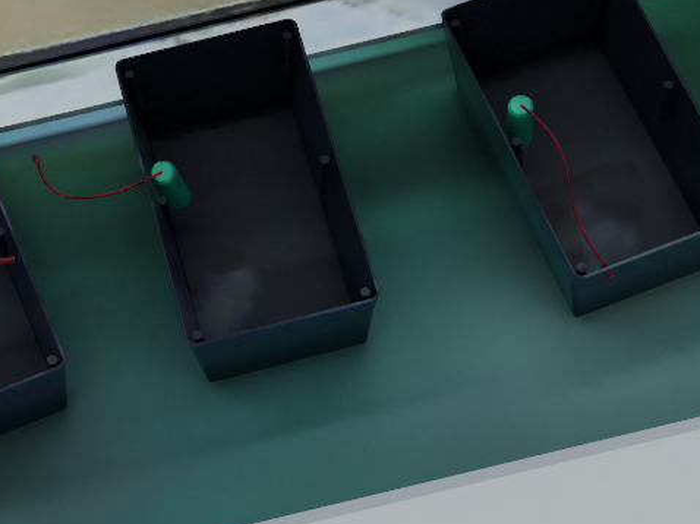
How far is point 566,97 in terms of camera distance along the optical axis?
1.892 metres

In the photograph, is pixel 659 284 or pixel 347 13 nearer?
pixel 659 284

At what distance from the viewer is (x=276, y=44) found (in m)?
1.835

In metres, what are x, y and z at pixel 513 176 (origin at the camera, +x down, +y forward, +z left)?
(-0.068, 1.786, -0.130)

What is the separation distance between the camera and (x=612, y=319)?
1.798 m

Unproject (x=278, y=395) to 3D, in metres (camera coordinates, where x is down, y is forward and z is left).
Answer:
(0.107, 1.778, 0.056)

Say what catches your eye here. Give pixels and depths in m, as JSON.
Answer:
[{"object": "speaker case", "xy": [601, 229], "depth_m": 1.833}]

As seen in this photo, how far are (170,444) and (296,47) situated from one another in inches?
13.43

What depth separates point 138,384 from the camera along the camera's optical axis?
1.787 m

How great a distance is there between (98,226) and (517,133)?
0.355m

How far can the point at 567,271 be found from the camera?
172.1cm

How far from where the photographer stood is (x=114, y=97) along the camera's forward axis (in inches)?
74.93

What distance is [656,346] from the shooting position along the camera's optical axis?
1.786 meters

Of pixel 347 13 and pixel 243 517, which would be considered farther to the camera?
pixel 347 13

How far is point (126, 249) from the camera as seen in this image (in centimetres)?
184.4

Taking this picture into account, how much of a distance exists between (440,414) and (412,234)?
0.163 m

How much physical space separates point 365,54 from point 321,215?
0.535ft
